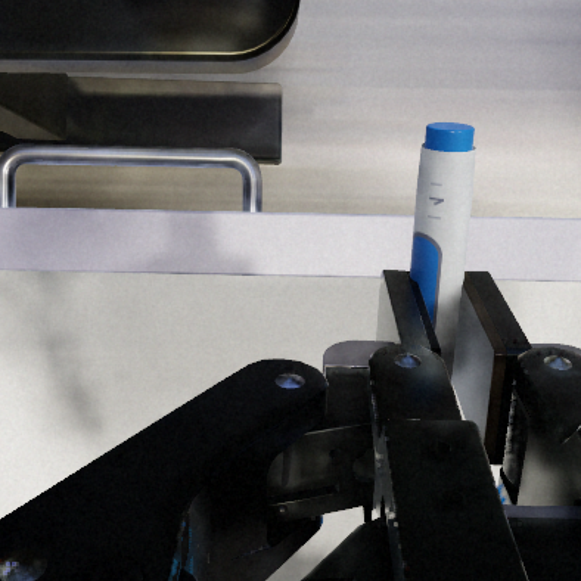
* **estimated depth of point [267, 74] (m):** 1.026
* **farther from lens, the marker located at [441, 272] or point [77, 345]:** point [77, 345]
* **spatial distance the marker located at [441, 272] to point [77, 345] (m):** 0.266
* **depth to point [499, 431] (m):** 0.137
* **deeper of point [379, 239] and point [308, 372]:** point [379, 239]
* **range point [347, 111] to point [308, 372] (m):** 0.940
* **point [369, 120] camera depth (m):** 1.027
* **Euclidean distance point [379, 239] to point [369, 120] (m):** 0.815
